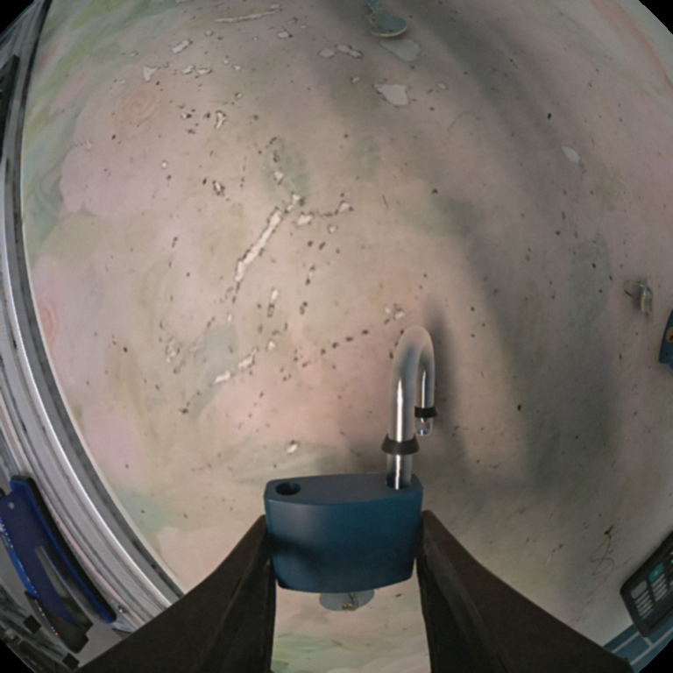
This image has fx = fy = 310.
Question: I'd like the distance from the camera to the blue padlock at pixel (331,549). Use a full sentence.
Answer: In this image, the depth of the blue padlock at pixel (331,549) is roughly 2.9 in.

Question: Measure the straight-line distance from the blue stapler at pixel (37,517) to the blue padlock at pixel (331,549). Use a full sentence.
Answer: Going straight from the blue stapler at pixel (37,517) to the blue padlock at pixel (331,549) covers 9.5 in.

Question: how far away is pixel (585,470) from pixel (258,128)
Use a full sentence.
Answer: A string stretched from pixel (258,128) to pixel (585,470) would measure 9.3 in.

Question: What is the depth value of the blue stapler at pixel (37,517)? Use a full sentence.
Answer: The blue stapler at pixel (37,517) appears at a camera distance of 5.0 in.

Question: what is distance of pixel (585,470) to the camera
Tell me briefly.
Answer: Pixel (585,470) has a depth from the camera of 4.7 in.

